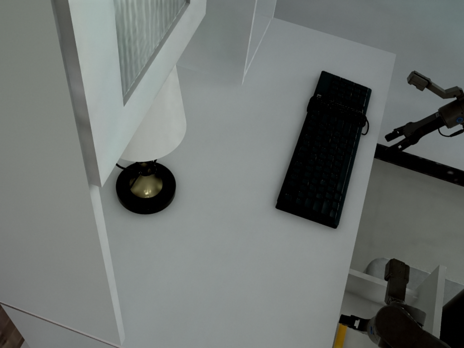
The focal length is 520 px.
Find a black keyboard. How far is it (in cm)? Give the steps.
Position in the image: (334, 157)
Opposite edges: (298, 139), (355, 158)
Span in the image = sqrt((355 - 298)^2 + (158 - 139)^2) = 60 px
True span ≈ 14.1 cm
Depth = focal length * true span / span in the image = 520 * 14.1 / 60 = 122.2 cm
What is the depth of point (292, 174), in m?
1.153
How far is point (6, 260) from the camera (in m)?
0.772
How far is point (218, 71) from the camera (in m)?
1.329
